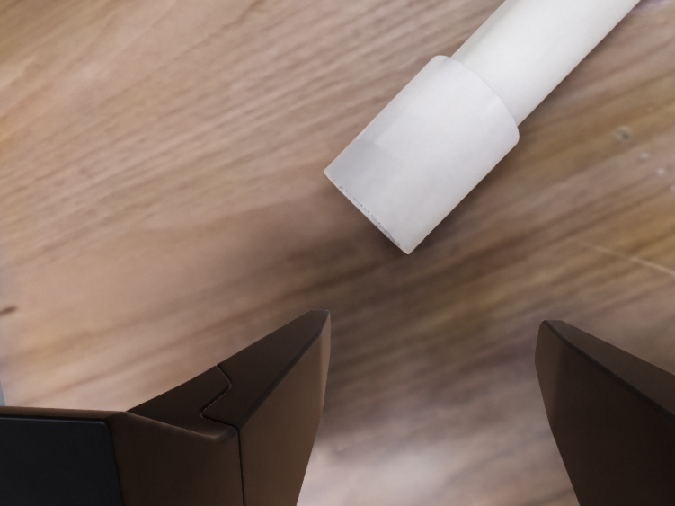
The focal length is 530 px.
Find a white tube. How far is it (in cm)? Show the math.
Location: (448, 119)
Endpoints: (489, 16), (559, 84)
Size in the image = √((559 - 489)² + (84 - 16)²) = 98 px
Actual size ≈ 2.6 cm
Distance from the camera = focal length · actual size / size in the image = 530 · 2.6 / 98 = 14.1 cm
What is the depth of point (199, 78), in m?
0.184
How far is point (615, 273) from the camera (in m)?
0.153
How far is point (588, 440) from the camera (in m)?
0.085
